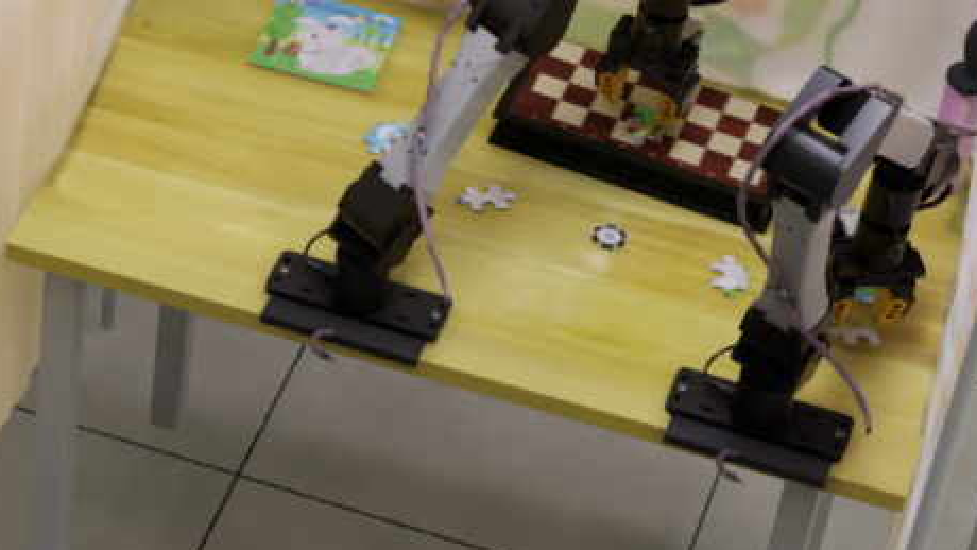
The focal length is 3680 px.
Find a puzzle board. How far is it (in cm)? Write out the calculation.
Pixel: (313, 26)
Edge pixels: (265, 27), (386, 57)
Apparent span = √((386 − 265)² + (57 − 27)²) = 125 px
Actual span ≈ 14.9 cm
Depth = focal length × actual span ÷ apparent span = 3680 × 14.9 ÷ 125 = 438.7 cm
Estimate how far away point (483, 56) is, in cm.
391.7
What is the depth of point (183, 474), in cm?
489.2
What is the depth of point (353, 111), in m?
4.292
